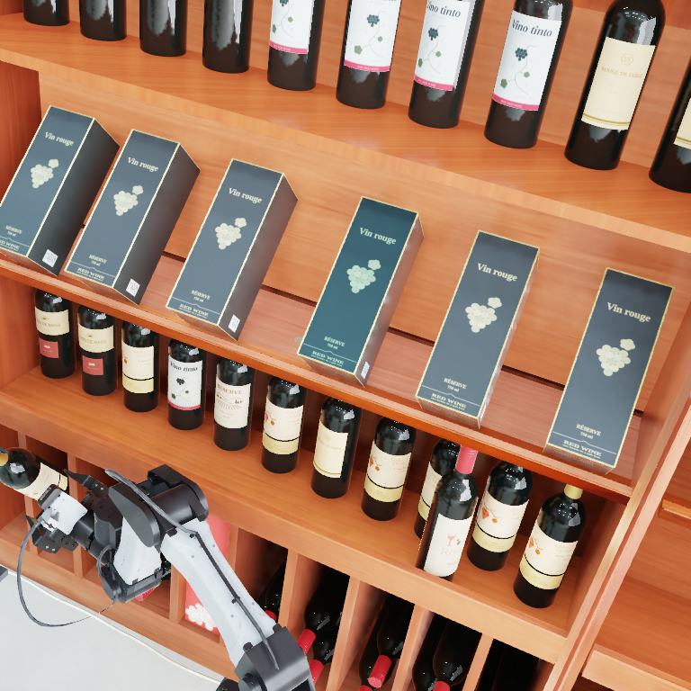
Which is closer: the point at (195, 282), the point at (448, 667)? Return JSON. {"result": "point at (195, 282)"}
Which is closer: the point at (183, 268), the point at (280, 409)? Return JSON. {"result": "point at (183, 268)"}
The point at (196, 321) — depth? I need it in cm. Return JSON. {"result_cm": 126}
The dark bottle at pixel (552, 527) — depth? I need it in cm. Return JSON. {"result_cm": 124}
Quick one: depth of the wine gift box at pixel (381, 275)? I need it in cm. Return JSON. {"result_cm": 118}
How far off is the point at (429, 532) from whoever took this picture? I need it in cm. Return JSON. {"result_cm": 129}
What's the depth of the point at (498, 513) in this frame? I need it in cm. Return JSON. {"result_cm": 132}
